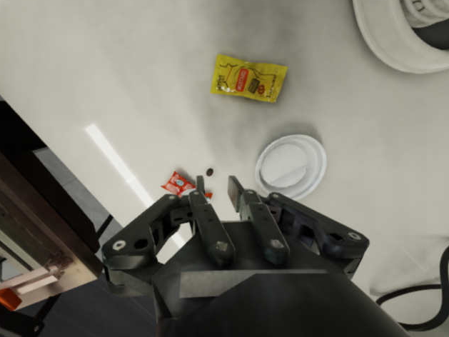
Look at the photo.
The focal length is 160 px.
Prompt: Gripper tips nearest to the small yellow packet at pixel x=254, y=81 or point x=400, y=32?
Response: The small yellow packet at pixel x=254, y=81

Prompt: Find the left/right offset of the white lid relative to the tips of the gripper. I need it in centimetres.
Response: Right: 9.9 cm

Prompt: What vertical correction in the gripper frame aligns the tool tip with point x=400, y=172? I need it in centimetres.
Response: Down: 1.5 cm

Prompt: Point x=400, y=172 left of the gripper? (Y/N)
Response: N

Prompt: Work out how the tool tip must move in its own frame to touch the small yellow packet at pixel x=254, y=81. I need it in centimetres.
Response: Right: 4.8 cm; up: 10.5 cm; forward: 3.8 cm

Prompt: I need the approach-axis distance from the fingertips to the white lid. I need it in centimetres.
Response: 4.3 cm

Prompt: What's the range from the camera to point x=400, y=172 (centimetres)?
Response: 24.2 cm

